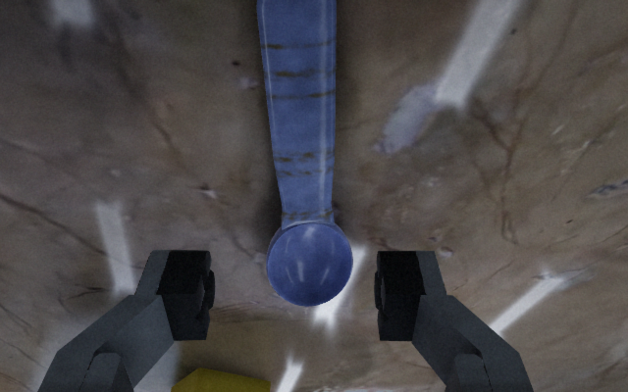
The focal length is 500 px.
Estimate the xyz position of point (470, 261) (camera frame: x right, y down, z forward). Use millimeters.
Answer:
(69, 29, 220)

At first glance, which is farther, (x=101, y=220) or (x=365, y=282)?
(x=365, y=282)

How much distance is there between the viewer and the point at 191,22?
126 millimetres

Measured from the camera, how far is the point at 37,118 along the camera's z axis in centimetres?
15.3

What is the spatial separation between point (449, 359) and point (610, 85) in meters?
0.091

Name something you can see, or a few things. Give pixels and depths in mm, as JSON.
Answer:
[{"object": "blue scoop", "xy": [305, 169], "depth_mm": 157}]

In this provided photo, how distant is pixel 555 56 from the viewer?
13.4 centimetres

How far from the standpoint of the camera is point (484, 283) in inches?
9.31

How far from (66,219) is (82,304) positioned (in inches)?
3.11

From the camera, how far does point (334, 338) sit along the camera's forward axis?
0.291 m

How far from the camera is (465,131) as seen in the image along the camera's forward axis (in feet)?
0.514

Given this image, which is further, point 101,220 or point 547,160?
point 101,220

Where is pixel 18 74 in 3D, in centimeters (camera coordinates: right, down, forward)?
(-8.2, -3.4, 14.0)

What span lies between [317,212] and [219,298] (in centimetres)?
10.2

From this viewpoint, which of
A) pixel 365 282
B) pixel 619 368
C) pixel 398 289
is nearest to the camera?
pixel 398 289

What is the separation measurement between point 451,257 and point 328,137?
0.323 feet

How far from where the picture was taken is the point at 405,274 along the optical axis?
122 millimetres

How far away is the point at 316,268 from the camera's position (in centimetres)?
21.6
